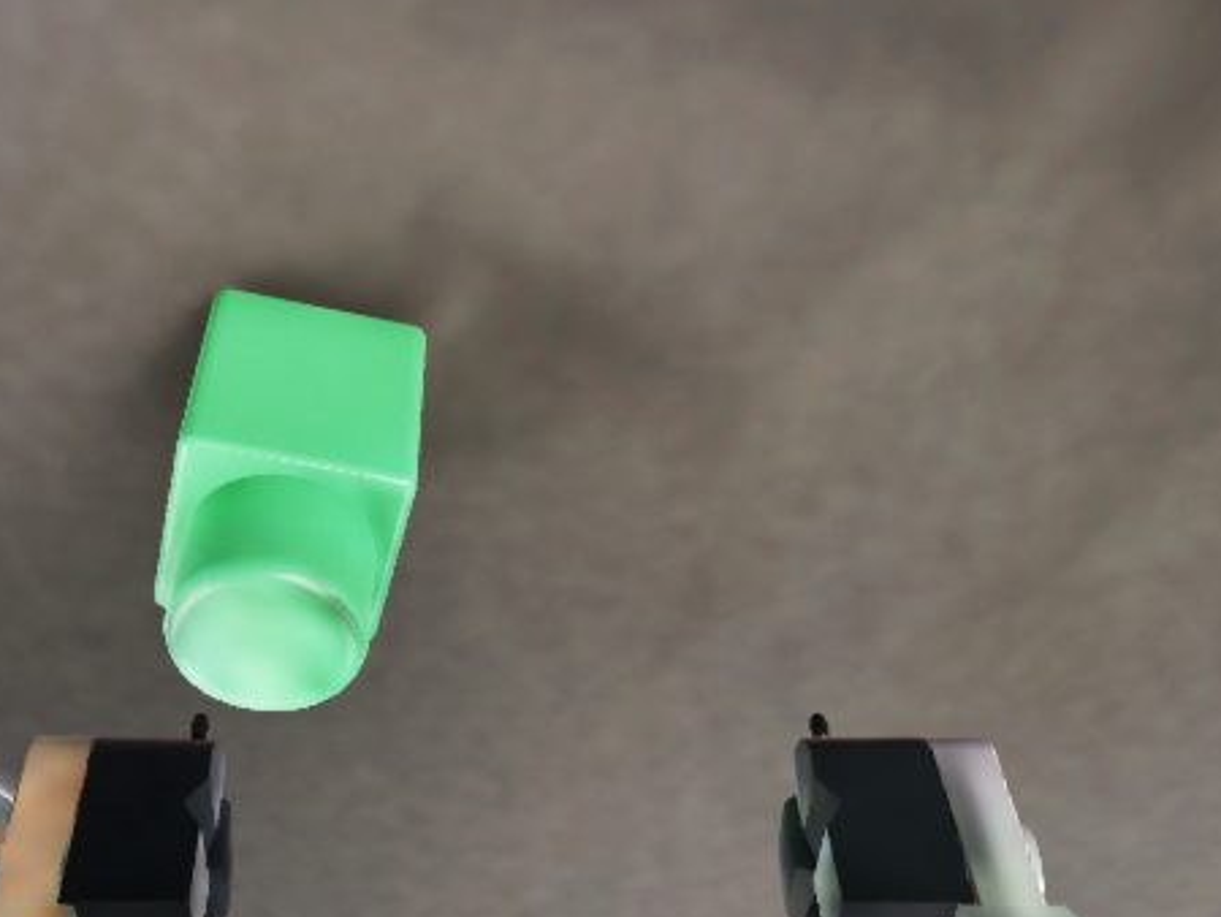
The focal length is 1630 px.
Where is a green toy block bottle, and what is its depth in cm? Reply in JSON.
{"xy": [245, 535], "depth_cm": 19.9}
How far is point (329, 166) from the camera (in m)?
0.221
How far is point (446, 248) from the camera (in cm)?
22.9
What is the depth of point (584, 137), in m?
0.218
